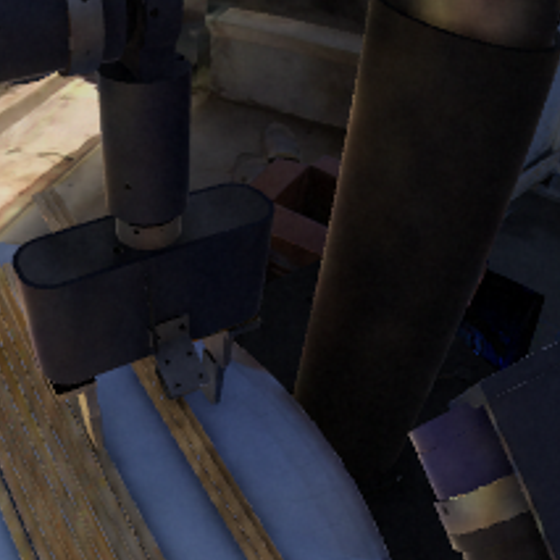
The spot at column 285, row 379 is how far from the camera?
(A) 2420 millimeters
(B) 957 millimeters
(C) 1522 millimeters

B

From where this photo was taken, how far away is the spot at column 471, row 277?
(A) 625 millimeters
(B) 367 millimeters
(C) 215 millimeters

A

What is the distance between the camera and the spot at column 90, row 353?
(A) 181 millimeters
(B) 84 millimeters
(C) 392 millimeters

C

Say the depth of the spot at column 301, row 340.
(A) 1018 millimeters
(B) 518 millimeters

A

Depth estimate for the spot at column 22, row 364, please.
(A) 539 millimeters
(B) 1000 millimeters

A

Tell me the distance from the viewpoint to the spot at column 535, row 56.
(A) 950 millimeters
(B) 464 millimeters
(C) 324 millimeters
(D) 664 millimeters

B

